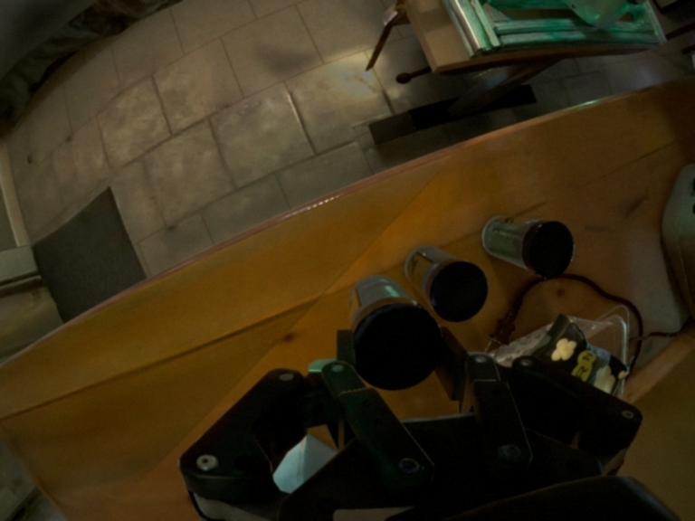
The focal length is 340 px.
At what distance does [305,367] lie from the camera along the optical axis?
0.328m

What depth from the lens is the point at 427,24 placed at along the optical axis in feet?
1.279

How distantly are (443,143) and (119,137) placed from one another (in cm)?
130.0

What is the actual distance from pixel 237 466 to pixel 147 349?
0.317 metres

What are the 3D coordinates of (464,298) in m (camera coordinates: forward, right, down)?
(0.225, 0.082, 0.027)

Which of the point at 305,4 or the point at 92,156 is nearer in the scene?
the point at 305,4

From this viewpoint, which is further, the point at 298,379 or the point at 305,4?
the point at 305,4

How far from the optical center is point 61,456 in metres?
0.349

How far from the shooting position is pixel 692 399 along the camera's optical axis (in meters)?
0.252

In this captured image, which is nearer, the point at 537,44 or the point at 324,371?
the point at 324,371

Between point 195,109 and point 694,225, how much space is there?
4.644 feet

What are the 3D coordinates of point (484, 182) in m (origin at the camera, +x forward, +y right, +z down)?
(0.301, 0.133, -0.076)

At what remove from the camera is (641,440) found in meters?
0.263

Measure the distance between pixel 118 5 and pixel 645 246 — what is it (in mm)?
1780

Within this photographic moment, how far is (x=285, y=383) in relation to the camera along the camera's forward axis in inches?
4.22

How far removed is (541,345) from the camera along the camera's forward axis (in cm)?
24.3

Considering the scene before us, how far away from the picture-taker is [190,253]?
1194 mm
